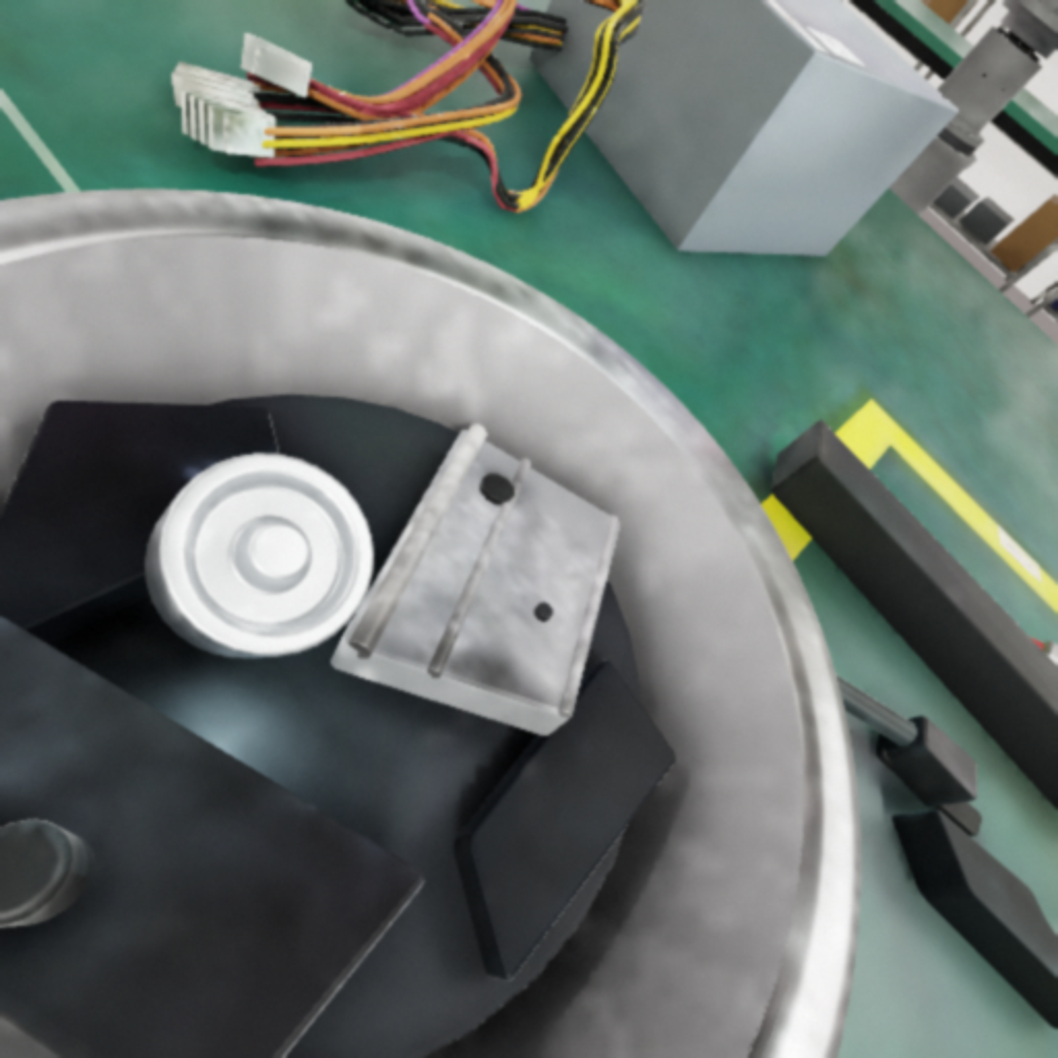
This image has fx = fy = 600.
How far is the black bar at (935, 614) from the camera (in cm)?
19.1
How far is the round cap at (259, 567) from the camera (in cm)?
8.0
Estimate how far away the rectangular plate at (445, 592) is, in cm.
9.8
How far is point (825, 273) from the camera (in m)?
0.353
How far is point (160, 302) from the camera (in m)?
0.102
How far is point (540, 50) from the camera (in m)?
0.323
